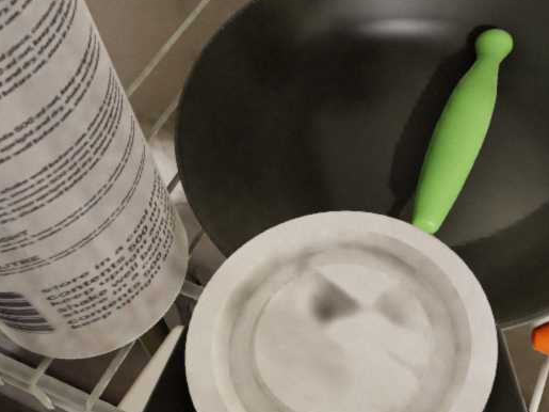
(1) Does the surface at 490,376 or the green utensil @ 471,94 sit farther from the camera?
(1) the green utensil @ 471,94
(2) the surface at 490,376
Solution: 1
(2) i need the depth for the surface at 382,369
(1) 10 cm
(2) 5 cm
(3) 2 cm
(4) 3 cm
Solution: 1
(3) How far is the green utensil @ 471,94 from the surface at 382,369?
(1) 11 cm
(2) 22 cm
Solution: 2
(4) What's the as-the-crow-flies distance from the surface at 490,376 to the surface at 366,181?
(1) 38 cm
(2) 65 cm
(3) 22 cm
(4) 13 cm
Solution: 3
(5) camera to the surface at 357,396 distance pls
(1) 5 cm
(2) 10 cm
(3) 2 cm
Solution: 2
(6) depth from camera for the surface at 434,297
(1) 10 cm
(2) 17 cm
Solution: 1
(7) Camera distance of the surface at 344,400?
(1) 10 cm
(2) 5 cm
Solution: 1
